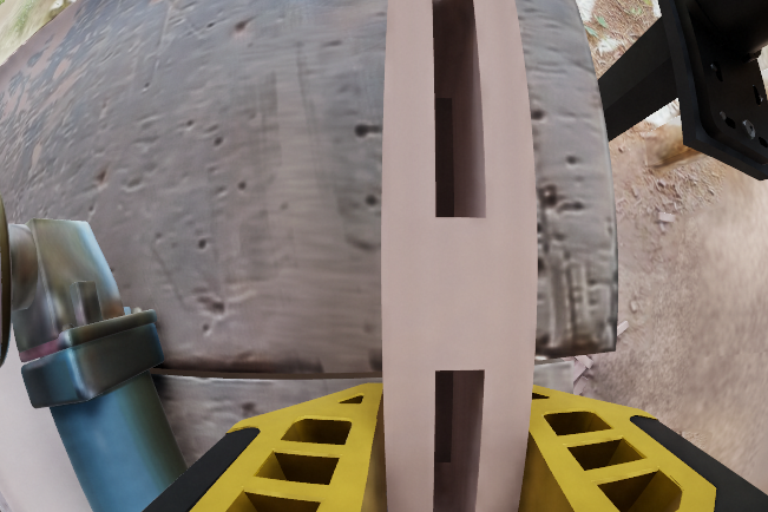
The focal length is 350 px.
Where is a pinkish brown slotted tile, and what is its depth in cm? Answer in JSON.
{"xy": [461, 26], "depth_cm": 5.9}
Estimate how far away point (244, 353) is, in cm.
14.8
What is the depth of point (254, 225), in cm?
14.5
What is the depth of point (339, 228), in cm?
14.6
